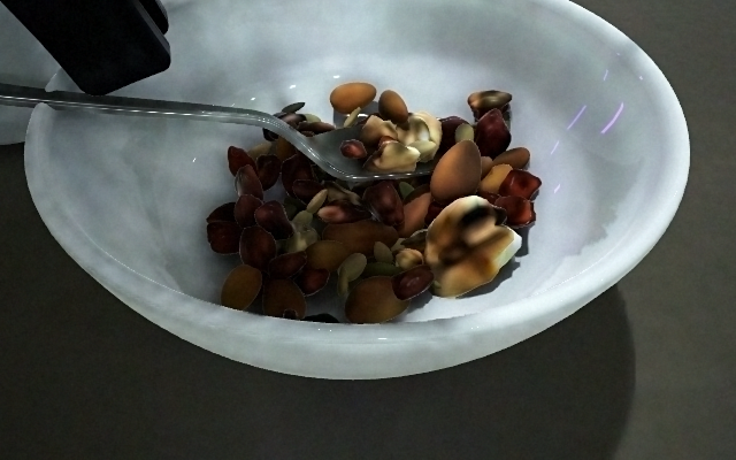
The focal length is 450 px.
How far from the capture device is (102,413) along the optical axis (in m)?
0.132

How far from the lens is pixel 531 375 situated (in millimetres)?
138

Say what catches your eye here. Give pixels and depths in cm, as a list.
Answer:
- cranberry [247, 204]: 14.5 cm

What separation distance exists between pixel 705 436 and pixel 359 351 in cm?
11.7

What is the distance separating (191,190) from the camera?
161 mm

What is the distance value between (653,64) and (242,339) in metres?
0.123

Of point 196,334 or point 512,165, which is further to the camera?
point 512,165

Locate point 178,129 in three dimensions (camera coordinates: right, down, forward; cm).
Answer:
(-6.9, -3.7, 16.5)

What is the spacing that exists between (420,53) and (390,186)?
0.073 metres

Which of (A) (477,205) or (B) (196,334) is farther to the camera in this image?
(A) (477,205)

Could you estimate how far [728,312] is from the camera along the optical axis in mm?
151

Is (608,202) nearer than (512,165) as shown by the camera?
Yes

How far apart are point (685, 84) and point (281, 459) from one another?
273 mm

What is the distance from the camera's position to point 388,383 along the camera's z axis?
0.137 meters

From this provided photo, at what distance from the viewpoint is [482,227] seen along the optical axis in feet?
0.426

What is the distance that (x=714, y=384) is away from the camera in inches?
5.31

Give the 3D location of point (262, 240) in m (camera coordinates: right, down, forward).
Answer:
(-0.031, 0.003, 0.133)

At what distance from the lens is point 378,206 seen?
0.486ft
